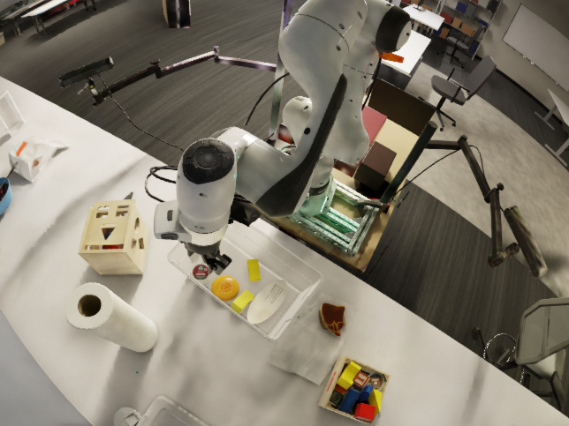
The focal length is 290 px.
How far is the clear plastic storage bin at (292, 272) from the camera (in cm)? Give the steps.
Real size ≈ 20.2 cm
Edge pixels: (219, 303), (268, 236)
Size in pixels = √((268 - 219)² + (303 - 236)²) = 83 px
Distance = focal length · real size / size in pixels = 290 · 20.2 / 83 = 70.6 cm
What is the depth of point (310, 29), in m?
0.336
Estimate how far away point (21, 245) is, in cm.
75.0
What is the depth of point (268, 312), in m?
0.731
